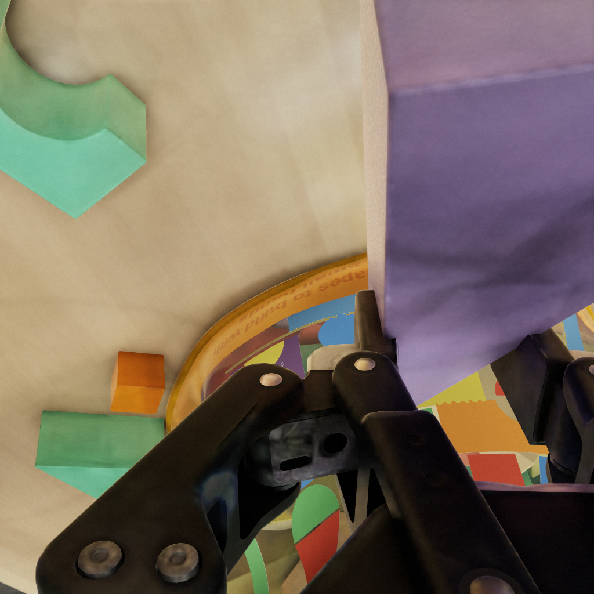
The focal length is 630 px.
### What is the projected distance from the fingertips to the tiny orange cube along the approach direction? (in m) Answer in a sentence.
Projected onto the approach axis, the distance from the fingertips to the tiny orange cube comes to 0.134 m.

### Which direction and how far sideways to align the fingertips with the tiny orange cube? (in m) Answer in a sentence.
In the left-right direction, the tiny orange cube is displaced from the claw by 0.125 m to the left.

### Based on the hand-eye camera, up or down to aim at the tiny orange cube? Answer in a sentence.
For the jaws to point directly at the tiny orange cube, the camera frame direction is down.

